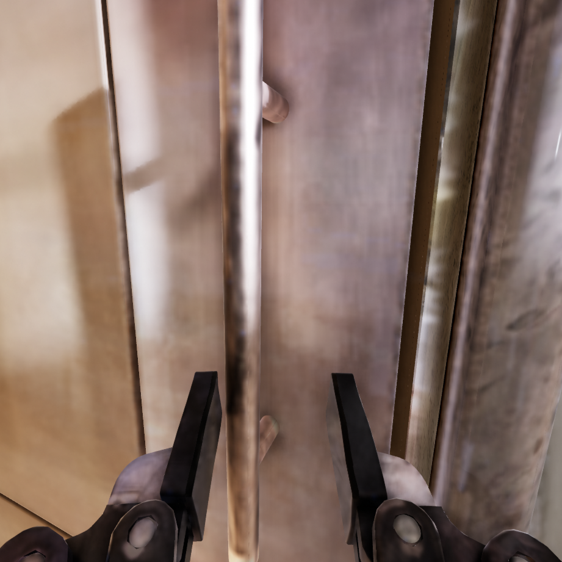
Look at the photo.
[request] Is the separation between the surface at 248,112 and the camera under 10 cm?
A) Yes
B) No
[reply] A) Yes
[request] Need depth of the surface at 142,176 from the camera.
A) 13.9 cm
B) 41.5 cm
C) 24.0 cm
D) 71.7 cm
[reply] A) 13.9 cm
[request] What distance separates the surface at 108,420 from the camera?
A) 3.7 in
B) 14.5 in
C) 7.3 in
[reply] C) 7.3 in
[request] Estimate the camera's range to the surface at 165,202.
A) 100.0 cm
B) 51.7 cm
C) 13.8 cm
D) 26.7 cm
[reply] C) 13.8 cm
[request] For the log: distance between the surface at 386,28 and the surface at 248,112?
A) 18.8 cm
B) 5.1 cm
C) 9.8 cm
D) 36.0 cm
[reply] B) 5.1 cm
